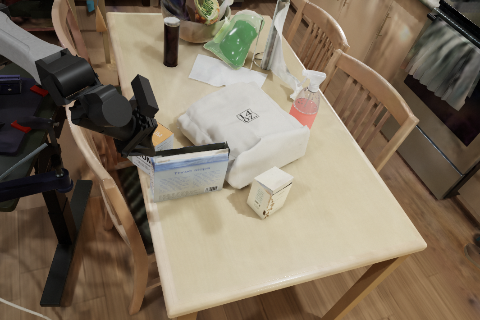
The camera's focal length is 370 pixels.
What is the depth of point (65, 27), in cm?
137.5
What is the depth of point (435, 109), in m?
2.177
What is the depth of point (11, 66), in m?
1.167
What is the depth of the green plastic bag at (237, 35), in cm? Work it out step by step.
Physical span ≈ 22.1 cm
Edge pixels: (220, 59), (255, 12)
Apparent span = √((255 − 220)² + (59 − 12)²) = 59 px
Distance from the camera = focal length × physical span ÷ apparent span = 370 × 22.1 ÷ 59 = 138.6 cm
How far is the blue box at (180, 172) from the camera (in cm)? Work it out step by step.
Physical span ≈ 19.9 cm
Edge pixels: (150, 177), (227, 166)
Apparent span = √((227 − 150)² + (177 − 166)²) = 78 px
Distance from the camera = focal length × physical span ÷ apparent span = 370 × 19.9 ÷ 78 = 94.4 cm
